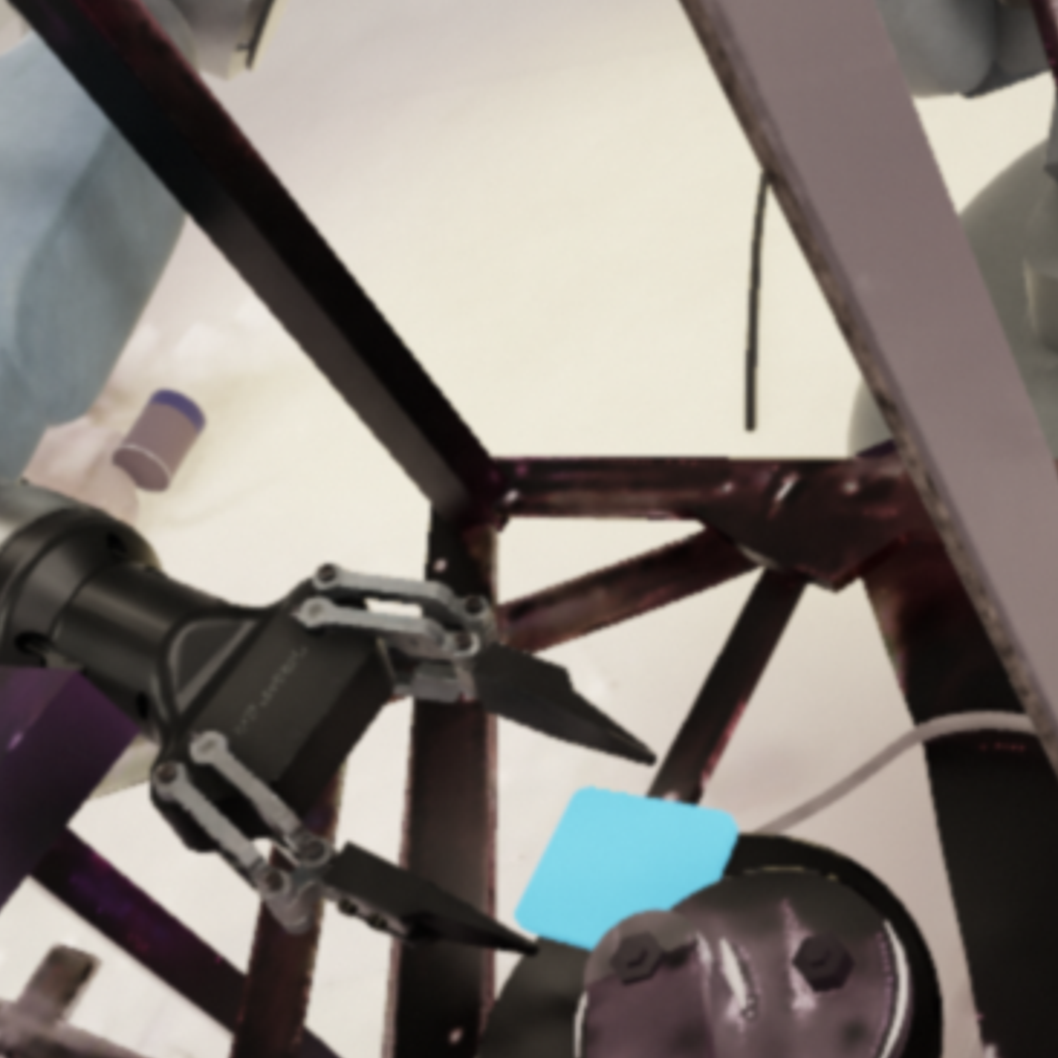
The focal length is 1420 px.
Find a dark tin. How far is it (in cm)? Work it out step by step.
Location: (148, 458)
Edges: (133, 482), (189, 396)
Span in the image = √((189 - 133)² + (482 - 396)²) = 103 px
Actual span ≈ 14.8 cm
Distance from the camera = focal length × actual span / span in the image = 1420 × 14.8 / 103 = 204.0 cm
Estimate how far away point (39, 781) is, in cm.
16.6
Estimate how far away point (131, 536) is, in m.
0.449
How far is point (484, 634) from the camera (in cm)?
42.3
